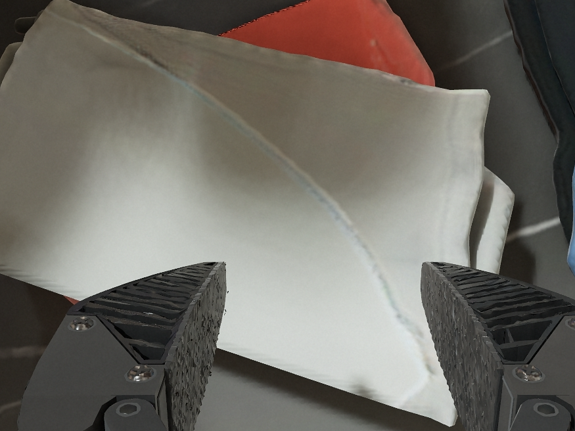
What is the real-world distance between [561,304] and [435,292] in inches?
1.30

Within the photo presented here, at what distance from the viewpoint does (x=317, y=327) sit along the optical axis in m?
0.301

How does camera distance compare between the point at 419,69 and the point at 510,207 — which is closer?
the point at 510,207

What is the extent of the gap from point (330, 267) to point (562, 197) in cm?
13.8

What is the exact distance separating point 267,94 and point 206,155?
0.038 meters

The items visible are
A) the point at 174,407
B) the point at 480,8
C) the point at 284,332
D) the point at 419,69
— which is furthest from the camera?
the point at 480,8

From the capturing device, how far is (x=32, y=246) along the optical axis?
33.2 centimetres

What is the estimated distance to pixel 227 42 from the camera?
0.320 m

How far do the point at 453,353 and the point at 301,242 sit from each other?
5.73 inches

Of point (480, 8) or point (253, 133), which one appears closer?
point (253, 133)

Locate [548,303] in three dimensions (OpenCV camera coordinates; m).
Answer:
(0.057, 0.019, 0.157)

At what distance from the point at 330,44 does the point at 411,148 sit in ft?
0.354

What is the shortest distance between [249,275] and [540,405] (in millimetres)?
197

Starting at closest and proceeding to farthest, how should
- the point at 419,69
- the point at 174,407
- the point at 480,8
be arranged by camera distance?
the point at 174,407 < the point at 419,69 < the point at 480,8

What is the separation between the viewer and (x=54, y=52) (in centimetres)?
33.9

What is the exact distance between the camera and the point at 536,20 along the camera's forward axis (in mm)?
370

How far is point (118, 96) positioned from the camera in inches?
13.07

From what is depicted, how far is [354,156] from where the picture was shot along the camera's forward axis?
304 millimetres

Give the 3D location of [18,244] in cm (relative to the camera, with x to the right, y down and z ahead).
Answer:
(-12.3, 1.3, 33.4)

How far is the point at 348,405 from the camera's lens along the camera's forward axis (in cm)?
38.8

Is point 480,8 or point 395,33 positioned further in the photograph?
point 480,8

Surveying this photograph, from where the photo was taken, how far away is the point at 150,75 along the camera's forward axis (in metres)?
0.329

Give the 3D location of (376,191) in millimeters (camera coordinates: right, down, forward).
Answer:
(37, -10, 302)
